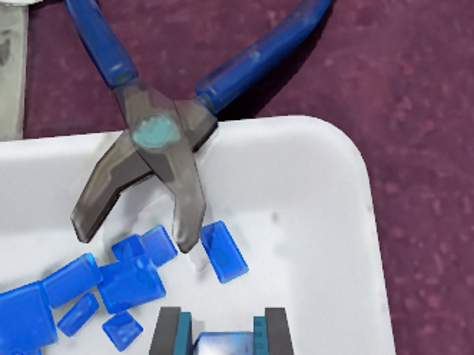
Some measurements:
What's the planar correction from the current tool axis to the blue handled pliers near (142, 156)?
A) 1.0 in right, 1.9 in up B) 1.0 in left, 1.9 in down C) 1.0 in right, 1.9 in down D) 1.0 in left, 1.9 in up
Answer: D)
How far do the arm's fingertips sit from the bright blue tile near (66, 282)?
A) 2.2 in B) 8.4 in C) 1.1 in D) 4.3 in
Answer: A)
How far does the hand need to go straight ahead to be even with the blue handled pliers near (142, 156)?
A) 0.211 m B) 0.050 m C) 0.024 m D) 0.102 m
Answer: C)
